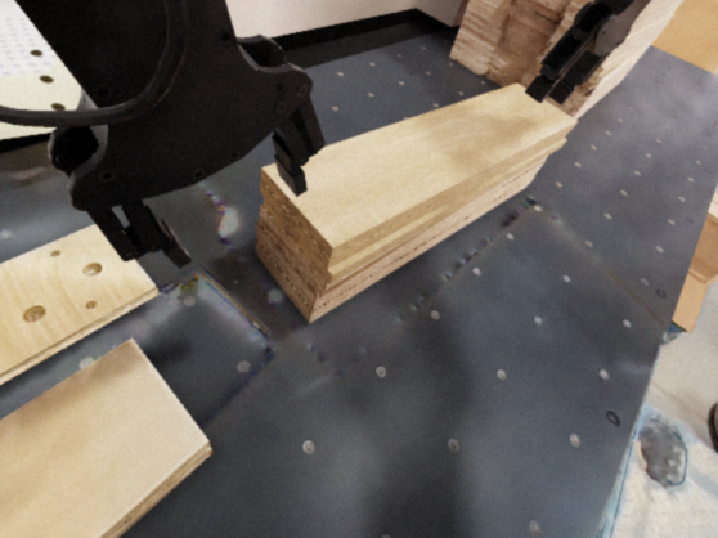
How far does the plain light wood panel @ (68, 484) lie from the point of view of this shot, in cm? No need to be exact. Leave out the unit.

21

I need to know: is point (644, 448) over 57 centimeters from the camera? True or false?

True.

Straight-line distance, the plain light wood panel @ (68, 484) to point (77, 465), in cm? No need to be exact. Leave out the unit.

1

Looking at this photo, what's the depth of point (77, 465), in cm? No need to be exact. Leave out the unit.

21

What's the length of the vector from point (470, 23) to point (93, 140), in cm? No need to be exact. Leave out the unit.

76

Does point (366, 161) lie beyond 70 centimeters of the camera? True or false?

False.

